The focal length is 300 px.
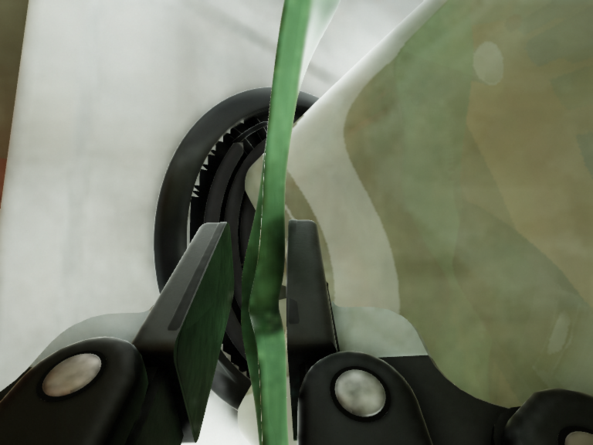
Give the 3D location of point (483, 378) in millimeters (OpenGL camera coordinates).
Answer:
(46, -38, -73)

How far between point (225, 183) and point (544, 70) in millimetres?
149

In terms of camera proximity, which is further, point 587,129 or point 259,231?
point 259,231

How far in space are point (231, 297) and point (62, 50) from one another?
0.150 metres

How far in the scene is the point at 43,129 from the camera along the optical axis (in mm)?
131

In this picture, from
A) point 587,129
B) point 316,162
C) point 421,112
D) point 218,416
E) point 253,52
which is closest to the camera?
point 587,129

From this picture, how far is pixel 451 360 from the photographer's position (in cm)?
8.1

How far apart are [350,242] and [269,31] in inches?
7.62

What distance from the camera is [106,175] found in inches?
5.81

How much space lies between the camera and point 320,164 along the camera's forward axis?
4.90 inches

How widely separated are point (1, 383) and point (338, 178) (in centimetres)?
14.7

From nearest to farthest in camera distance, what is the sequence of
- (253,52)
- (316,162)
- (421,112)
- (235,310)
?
1. (421,112)
2. (316,162)
3. (235,310)
4. (253,52)

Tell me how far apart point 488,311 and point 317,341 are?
5.9 centimetres

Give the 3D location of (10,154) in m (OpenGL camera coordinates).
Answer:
(-0.118, 0.028, -0.124)

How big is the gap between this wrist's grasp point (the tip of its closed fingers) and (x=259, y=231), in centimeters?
1.6

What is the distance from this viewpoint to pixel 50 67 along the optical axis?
136mm

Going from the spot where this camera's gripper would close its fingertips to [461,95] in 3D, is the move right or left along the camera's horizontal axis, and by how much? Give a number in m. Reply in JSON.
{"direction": "right", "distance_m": 0.051}

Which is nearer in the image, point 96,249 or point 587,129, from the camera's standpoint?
point 587,129

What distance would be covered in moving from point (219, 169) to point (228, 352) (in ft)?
0.360

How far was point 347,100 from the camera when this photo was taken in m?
0.111

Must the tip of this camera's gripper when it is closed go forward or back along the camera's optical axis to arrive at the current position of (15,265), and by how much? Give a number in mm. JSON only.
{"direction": "forward", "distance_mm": 43}

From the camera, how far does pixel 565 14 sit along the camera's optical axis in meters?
0.061

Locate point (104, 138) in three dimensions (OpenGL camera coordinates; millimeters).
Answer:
(-96, 42, -150)

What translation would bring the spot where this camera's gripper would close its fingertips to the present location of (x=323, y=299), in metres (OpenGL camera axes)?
(0.012, -0.002, 0.030)

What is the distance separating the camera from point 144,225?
0.507 feet

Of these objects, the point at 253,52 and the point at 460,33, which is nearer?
the point at 460,33

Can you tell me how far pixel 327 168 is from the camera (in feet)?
0.398
